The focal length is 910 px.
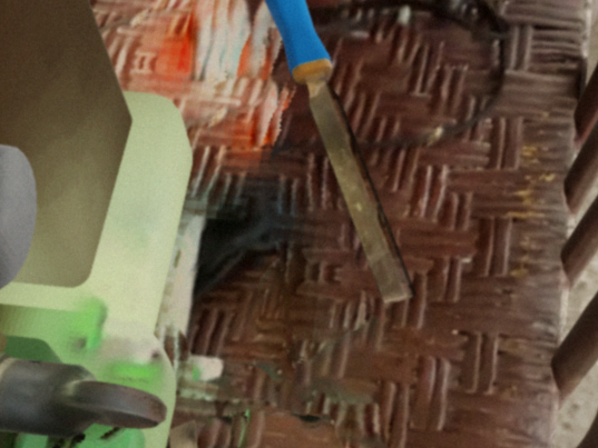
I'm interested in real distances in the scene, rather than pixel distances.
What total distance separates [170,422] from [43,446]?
0.079 m

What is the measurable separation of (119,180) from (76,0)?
4.00 inches

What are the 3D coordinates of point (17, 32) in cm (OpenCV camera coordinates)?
(-9.6, -6.6, 31.3)

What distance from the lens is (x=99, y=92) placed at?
402 mm

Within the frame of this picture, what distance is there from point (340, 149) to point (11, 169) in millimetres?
269

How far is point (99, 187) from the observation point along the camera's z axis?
41.6 cm

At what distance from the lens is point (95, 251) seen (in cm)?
41.9

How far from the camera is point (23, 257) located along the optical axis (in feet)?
0.788

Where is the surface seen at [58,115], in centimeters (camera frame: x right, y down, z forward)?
(-9.4, -4.3, 35.8)

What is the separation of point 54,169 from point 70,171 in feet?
0.060

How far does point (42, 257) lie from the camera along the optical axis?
38.7 centimetres

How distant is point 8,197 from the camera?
0.743 feet

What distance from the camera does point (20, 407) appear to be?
289mm

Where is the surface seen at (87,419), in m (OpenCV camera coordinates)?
(-0.067, 0.062, 0.293)

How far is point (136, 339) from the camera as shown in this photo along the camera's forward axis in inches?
15.74

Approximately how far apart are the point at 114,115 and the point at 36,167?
89 millimetres

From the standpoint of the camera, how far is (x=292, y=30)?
0.510 metres
